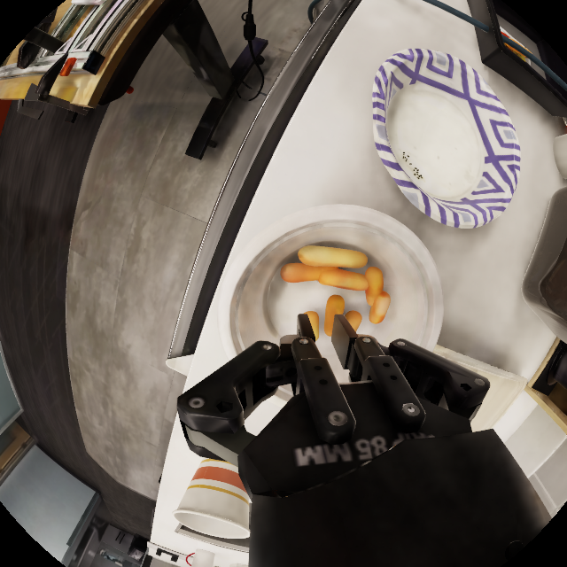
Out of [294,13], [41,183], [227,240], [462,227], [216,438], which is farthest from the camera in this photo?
[41,183]

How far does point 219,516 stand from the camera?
15.7cm

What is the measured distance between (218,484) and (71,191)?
1605 mm

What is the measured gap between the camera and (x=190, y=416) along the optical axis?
0.07 metres

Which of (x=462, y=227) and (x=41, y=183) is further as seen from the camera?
(x=41, y=183)

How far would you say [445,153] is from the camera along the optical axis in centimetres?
16.1

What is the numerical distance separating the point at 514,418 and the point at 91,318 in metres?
1.89

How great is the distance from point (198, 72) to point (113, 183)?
76.7 centimetres

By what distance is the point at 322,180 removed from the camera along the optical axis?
0.583 ft

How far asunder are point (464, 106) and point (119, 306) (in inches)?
60.47

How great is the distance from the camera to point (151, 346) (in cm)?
123.5

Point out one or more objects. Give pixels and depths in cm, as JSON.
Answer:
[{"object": "carrot", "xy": [382, 303], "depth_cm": 18.3}, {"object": "patterned bowl", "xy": [423, 97], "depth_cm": 14.7}]

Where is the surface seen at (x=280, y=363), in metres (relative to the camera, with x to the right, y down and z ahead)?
(-0.001, 0.038, 0.112)

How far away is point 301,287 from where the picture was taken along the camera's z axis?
7.93 inches

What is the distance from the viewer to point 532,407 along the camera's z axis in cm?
25.1

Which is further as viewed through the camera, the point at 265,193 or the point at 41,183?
the point at 41,183

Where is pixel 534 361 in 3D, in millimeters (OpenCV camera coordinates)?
(383, 119, 220)

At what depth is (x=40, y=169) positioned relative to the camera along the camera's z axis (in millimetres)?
943
